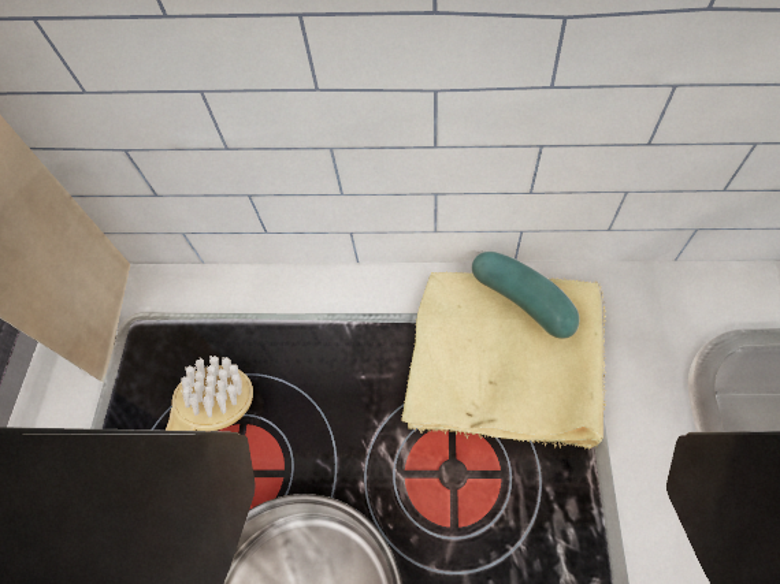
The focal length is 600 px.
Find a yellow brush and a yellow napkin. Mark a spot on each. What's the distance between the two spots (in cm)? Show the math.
Yellow brush: at (210, 410), depth ≈ 30.5 cm
Yellow napkin: at (468, 387), depth ≈ 32.7 cm
Offset in the image plane ≈ 13.4 cm
Depth offset = 32.7 − 30.5 = 2.2 cm
Distance = √(offset in the image plane² + depth offset²) = √(13.4² + 2.2²) = 13.6 cm
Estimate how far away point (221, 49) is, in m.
0.23
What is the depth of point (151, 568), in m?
0.06
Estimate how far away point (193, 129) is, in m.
0.27
